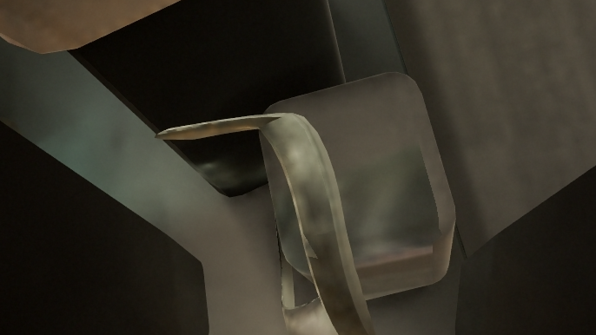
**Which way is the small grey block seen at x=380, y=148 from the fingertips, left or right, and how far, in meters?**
0.009 metres to the right

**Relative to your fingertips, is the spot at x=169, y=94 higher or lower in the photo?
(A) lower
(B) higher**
B

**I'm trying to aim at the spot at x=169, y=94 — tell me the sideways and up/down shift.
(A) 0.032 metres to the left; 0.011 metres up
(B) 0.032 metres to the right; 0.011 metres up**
A

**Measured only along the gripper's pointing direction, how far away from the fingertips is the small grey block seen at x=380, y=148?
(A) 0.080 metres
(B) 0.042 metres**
B

